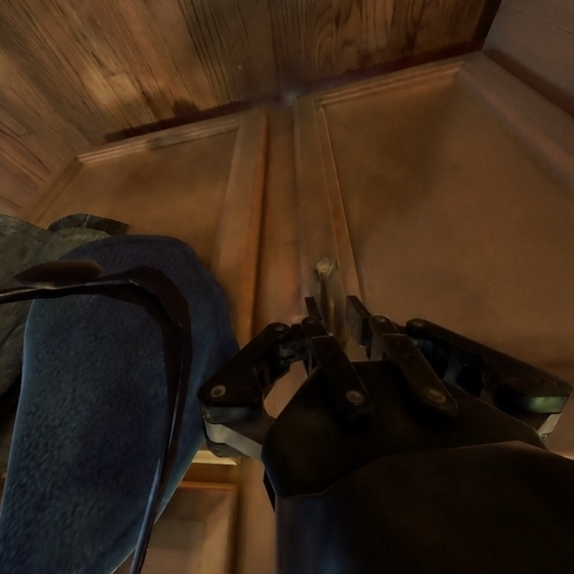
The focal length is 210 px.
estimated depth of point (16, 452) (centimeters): 12
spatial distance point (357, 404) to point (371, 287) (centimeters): 15
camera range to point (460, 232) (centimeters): 21
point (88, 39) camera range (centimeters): 44
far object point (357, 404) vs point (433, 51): point (433, 51)
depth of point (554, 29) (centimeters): 27
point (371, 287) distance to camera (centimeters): 20
